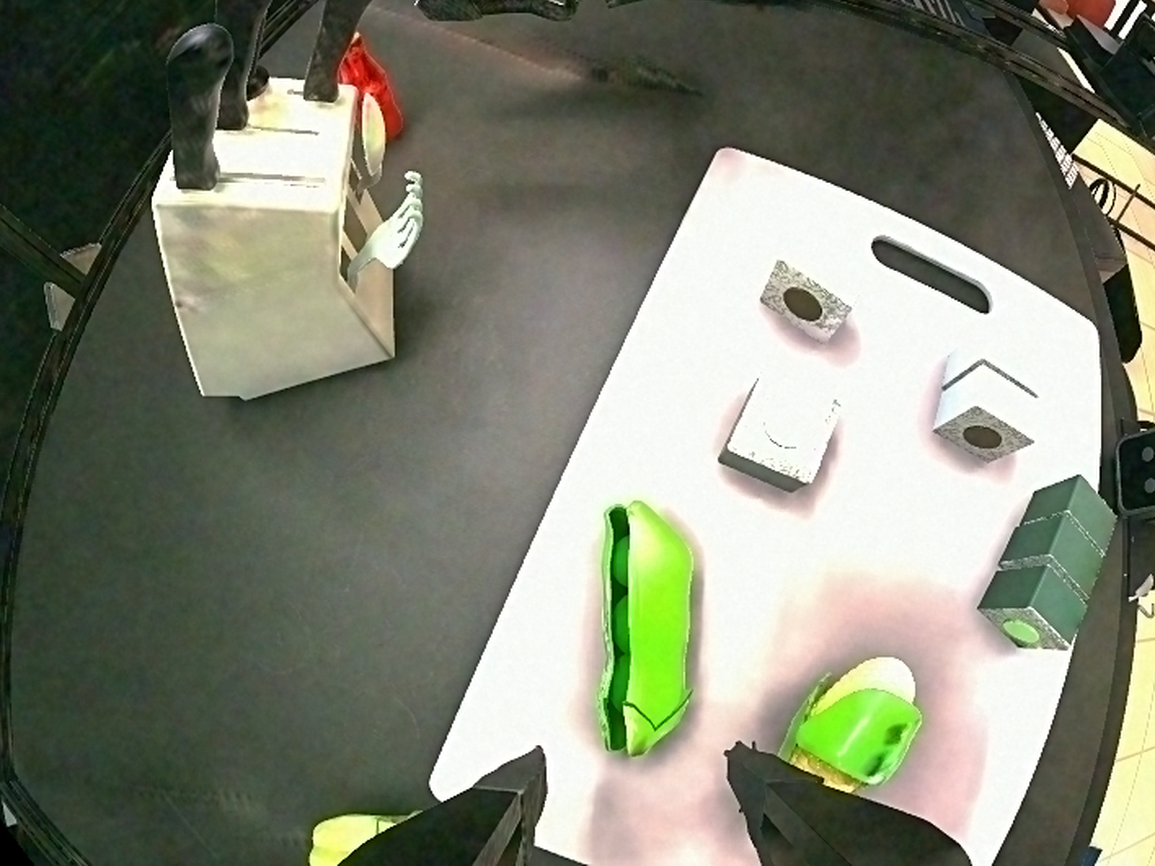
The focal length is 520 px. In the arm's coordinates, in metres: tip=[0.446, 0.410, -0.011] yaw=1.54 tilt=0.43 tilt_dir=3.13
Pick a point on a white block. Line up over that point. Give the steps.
White block: at (989, 341)
Where the gripper would land: (633, 732)
Gap right in the picture ≈ 0.156 m
Gap up in the picture ≈ 0.139 m
Picture right, in the arm's axes = (cos(yaw), sin(yaw)) = (cos(1.54), sin(1.54)) = (0.031, 1.000)
Picture up, in the arm's axes = (-sin(yaw), cos(yaw)) = (-1.000, 0.031)
Move = gap right * picture right + gap up * picture up = 0.156 * (0.031, 1.000) + 0.139 * (-1.000, 0.031) = (-0.134, 0.160) m
New position = tip + move = (0.446, 0.410) + (-0.134, 0.160) = (0.312, 0.570) m
Length of the move = sqrt((-0.134)^2 + 0.160^2) = 0.209 m
Lined up already (within 0.02 m)? 0.209 >= 0.02, so no
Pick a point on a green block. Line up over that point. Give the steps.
Green block: at (1087, 516)
Where the gripper would land: (633, 732)
Gap right in the picture ≈ 0.199 m
Gap up in the picture ≈ 0.057 m
Picture right, in the arm's axes = (cos(yaw), sin(yaw)) = (cos(1.54), sin(1.54)) = (0.031, 1.000)
Picture up, in the arm's axes = (-sin(yaw), cos(yaw)) = (-1.000, 0.031)
Move = gap right * picture right + gap up * picture up = 0.199 * (0.031, 1.000) + 0.057 * (-1.000, 0.031) = (-0.051, 0.201) m
New position = tip + move = (0.446, 0.410) + (-0.051, 0.201) = (0.395, 0.611) m
Length of the move = sqrt((-0.051)^2 + 0.201^2) = 0.207 m
Lined up already (within 0.02 m)? 0.207 >= 0.02, so no
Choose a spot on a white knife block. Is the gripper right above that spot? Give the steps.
White knife block: at (286, 313)
Where the gripper would land: (633, 732)
Gap right in the picture ≈ -0.132 m
Gap up in the picture ≈ 0.141 m
Picture right, in the arm's axes = (cos(yaw), sin(yaw)) = (cos(1.54), sin(1.54)) = (0.031, 1.000)
Picture up, in the arm's axes = (-sin(yaw), cos(yaw)) = (-1.000, 0.031)
Move = gap right * picture right + gap up * picture up = -0.132 * (0.031, 1.000) + 0.141 * (-1.000, 0.031) = (-0.145, -0.128) m
New position = tip + move = (0.446, 0.410) + (-0.145, -0.128) = (0.301, 0.282) m
Length of the move = sqrt((-0.145)^2 + (-0.128)^2) = 0.193 m
Lined up (within 0.02 m)? 0.193 >= 0.02, so no
